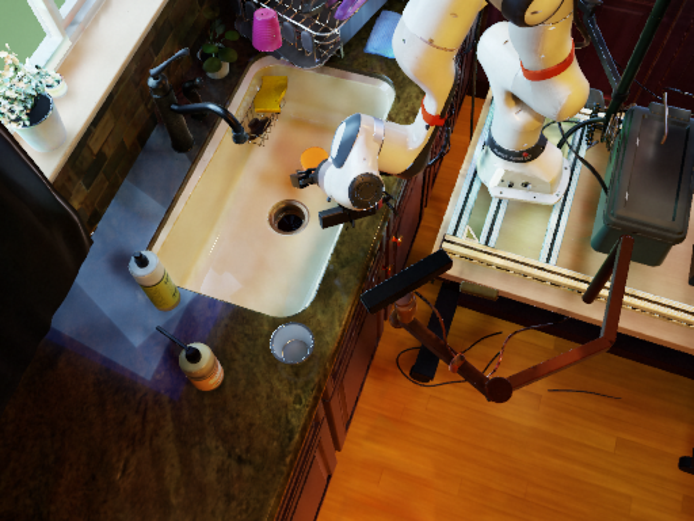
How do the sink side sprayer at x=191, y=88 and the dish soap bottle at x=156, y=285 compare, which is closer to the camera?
the dish soap bottle
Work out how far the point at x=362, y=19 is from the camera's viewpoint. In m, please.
roughly 1.78m
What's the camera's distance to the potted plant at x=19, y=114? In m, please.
roughly 1.25m
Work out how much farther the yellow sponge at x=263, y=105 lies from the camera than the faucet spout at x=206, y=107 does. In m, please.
roughly 0.39m
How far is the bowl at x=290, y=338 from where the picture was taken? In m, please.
roughly 1.45m
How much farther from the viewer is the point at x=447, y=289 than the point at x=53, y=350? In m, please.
roughly 0.87m
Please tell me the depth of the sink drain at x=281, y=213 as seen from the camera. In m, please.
roughly 1.91m
